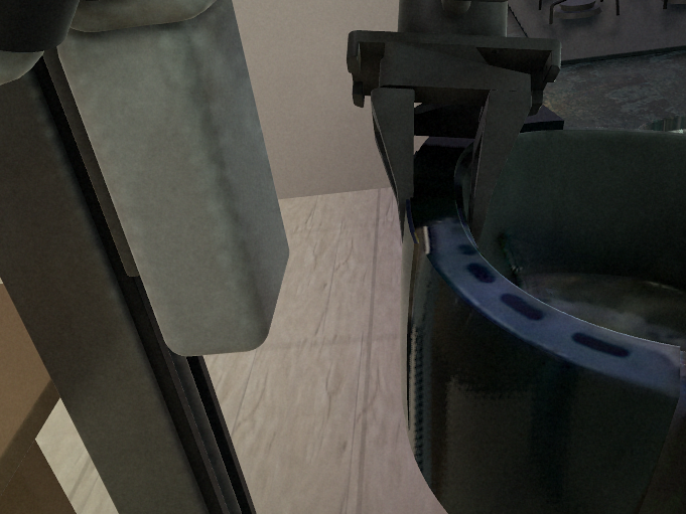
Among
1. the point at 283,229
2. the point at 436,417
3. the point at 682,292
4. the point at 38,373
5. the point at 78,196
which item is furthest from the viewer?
the point at 38,373

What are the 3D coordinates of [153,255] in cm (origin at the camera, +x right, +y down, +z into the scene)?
(-14.7, -0.1, 54.3)

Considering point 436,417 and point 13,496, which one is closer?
point 436,417

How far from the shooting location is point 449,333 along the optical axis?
0.898 feet

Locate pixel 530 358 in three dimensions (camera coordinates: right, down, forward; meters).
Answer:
(0.066, 0.036, 0.240)

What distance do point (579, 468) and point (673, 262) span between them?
259 millimetres

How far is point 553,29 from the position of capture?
1269 millimetres

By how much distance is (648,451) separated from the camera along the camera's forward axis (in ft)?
0.76

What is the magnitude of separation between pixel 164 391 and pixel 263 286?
172 mm

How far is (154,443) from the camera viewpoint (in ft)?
2.31

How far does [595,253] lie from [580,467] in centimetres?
24.7

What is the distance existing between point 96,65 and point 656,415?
15.92 inches

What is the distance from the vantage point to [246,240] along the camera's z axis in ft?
1.82

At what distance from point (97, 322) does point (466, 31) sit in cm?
44.0

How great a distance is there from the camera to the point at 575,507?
10.13 inches

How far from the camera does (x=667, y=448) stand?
10.66 inches

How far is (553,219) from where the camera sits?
1.477 ft

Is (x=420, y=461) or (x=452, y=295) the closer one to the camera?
(x=452, y=295)

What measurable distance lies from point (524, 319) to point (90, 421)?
56.3 centimetres

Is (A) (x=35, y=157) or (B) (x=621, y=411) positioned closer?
(B) (x=621, y=411)

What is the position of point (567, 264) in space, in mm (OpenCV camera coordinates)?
(155, 5, 468)

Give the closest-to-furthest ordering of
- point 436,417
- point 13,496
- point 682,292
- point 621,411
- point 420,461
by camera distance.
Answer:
point 621,411
point 436,417
point 420,461
point 682,292
point 13,496

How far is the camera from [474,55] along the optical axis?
0.32m
